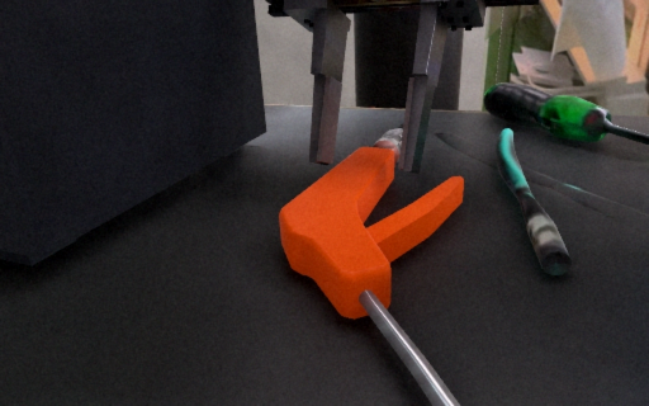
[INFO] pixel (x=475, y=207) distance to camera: 24.7 centimetres.
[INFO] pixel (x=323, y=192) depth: 22.4 centimetres.
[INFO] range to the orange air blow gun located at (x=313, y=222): 19.4 centimetres.
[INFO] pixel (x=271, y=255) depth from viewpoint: 21.0 centimetres.
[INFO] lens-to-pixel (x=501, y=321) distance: 16.1 centimetres.
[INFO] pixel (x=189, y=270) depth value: 20.1 centimetres.
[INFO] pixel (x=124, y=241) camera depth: 23.0 centimetres.
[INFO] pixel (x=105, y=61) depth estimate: 21.3 centimetres.
